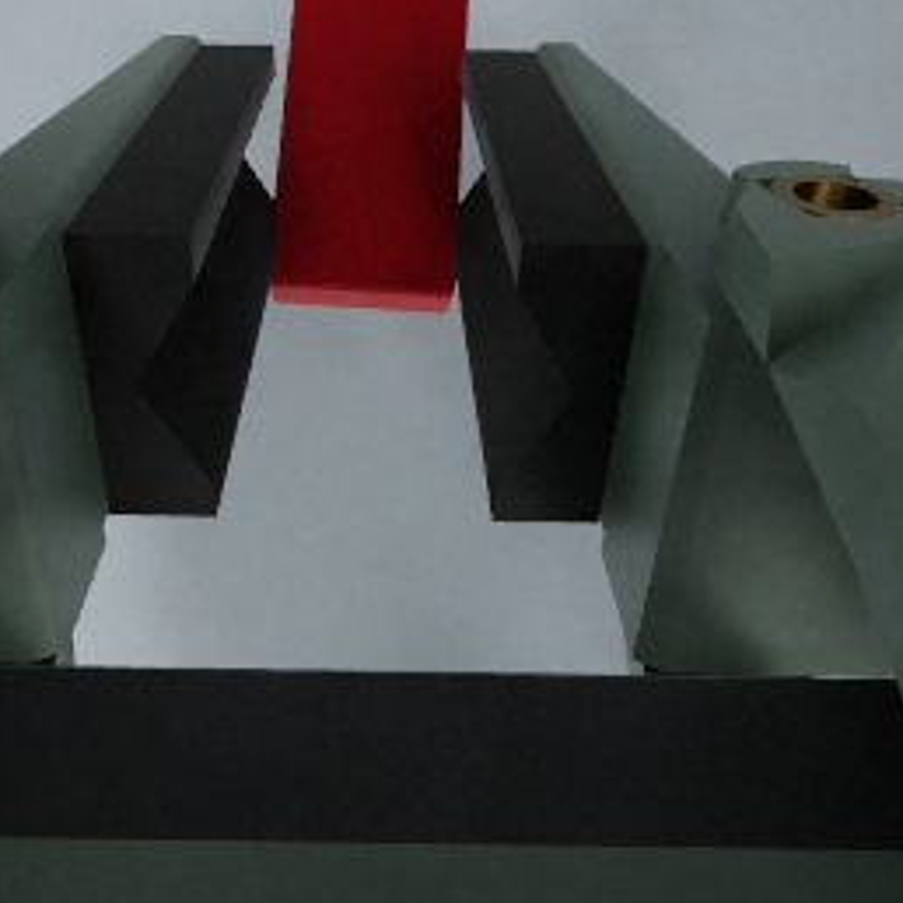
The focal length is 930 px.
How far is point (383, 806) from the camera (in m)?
0.023
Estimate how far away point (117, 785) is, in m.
0.023
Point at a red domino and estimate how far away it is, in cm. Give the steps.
Pixel: (393, 19)
Edge pixels: (283, 119), (461, 129)
Span in the image = sqrt((461 - 283)^2 + (129 - 119)^2) = 178 px
Physical span ≈ 2.0 cm
Distance from the camera = focal length * physical span / span in the image = 930 * 2.0 / 178 = 10.4 cm
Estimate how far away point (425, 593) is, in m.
0.149
